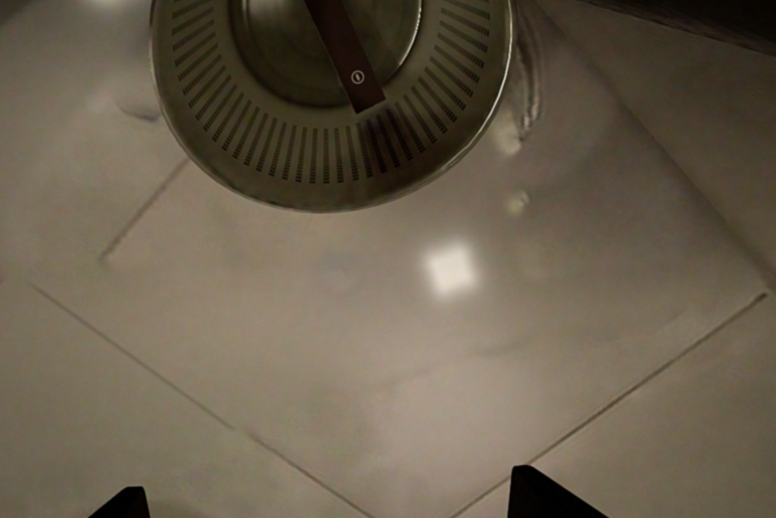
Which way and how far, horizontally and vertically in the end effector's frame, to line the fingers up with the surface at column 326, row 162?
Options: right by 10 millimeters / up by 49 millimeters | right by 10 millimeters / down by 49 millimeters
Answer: right by 10 millimeters / down by 49 millimeters
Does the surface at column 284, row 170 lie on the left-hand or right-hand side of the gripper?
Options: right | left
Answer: left
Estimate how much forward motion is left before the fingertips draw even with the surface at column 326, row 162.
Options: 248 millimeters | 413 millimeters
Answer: 413 millimeters
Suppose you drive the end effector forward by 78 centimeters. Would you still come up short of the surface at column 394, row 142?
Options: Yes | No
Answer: No
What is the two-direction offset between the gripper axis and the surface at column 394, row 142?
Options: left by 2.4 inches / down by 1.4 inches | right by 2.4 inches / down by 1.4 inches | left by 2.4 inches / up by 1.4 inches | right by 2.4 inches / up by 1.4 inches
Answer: right by 2.4 inches / down by 1.4 inches
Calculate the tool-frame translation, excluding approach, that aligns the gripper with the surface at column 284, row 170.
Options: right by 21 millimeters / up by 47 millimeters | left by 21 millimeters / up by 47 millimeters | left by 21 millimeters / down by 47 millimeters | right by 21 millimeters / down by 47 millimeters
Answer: left by 21 millimeters / down by 47 millimeters
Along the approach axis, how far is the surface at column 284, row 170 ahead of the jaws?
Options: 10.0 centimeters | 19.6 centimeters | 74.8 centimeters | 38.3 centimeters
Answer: 38.3 centimeters
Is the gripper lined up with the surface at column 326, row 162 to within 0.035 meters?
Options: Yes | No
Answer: No
